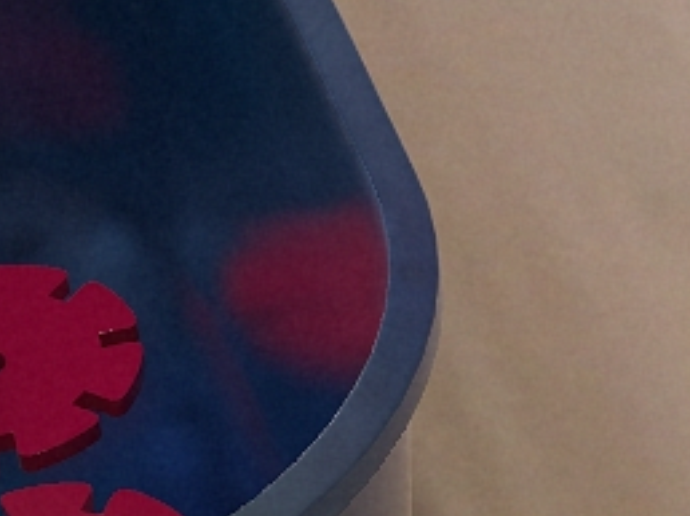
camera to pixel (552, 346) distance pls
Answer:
26.7 inches
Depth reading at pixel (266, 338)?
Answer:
25.6 inches
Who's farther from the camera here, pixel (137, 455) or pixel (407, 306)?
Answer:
pixel (137, 455)
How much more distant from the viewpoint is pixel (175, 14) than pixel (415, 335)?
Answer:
3.4 inches
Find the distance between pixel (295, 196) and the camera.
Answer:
24.7 inches
